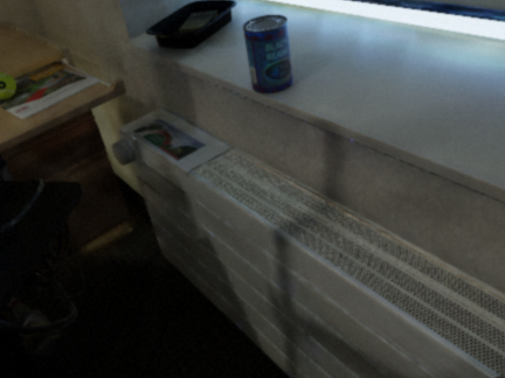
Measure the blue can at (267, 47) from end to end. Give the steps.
Physical span ≈ 13.4 cm
Endpoints: (264, 15), (272, 93)
Span in pixels = √((272 − 264)² + (93 − 15)²) = 78 px
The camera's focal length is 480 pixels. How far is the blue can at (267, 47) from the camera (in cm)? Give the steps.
Depth = focal length × physical span ÷ span in pixels = 480 × 13.4 ÷ 78 = 82.5 cm
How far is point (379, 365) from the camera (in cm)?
73.0
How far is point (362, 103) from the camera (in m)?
0.748
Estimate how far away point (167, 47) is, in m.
1.110
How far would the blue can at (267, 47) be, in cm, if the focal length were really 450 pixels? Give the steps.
Depth = focal length × physical span ÷ span in pixels = 450 × 13.4 ÷ 78 = 77.3 cm
